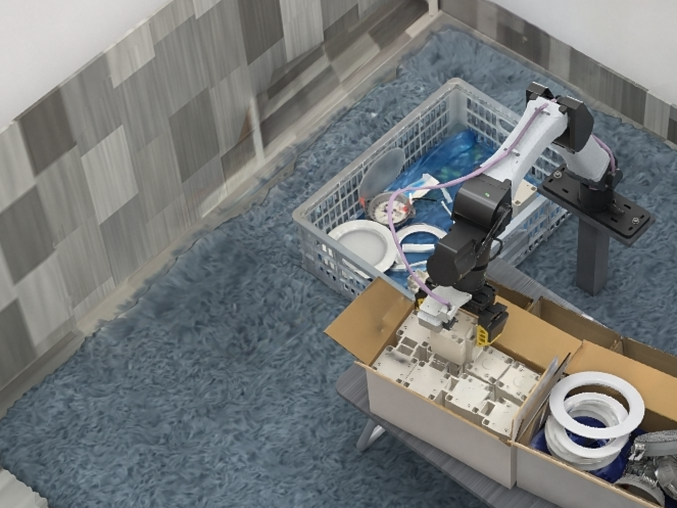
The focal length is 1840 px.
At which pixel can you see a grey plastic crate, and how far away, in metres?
(378, 155), 3.621 metres

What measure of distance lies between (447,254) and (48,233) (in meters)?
0.899

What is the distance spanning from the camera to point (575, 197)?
10.947 ft

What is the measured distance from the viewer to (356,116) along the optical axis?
12.630 feet

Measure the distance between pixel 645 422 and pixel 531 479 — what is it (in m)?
0.204

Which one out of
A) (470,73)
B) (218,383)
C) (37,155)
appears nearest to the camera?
(37,155)

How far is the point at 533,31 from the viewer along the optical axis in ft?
12.655

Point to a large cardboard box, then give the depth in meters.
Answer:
(372, 313), 3.034 meters

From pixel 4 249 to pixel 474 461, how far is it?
93.2cm

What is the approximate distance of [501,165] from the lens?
2847 mm

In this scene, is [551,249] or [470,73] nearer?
[551,249]

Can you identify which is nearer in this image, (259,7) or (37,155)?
(37,155)

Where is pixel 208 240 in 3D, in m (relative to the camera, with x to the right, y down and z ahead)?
(-0.259, -0.026, 3.665)

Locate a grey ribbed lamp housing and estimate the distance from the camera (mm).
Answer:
(663,446), 2808 mm

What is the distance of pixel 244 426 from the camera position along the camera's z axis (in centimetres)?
338.8

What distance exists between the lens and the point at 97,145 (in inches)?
131.35

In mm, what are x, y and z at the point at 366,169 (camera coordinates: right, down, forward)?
(54, -167, 3619)

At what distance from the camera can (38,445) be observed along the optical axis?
3.388 m

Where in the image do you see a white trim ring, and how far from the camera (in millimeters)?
(631, 422), 2857 millimeters

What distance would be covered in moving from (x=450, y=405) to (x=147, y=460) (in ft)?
2.197

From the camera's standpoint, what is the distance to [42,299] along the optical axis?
11.316 ft
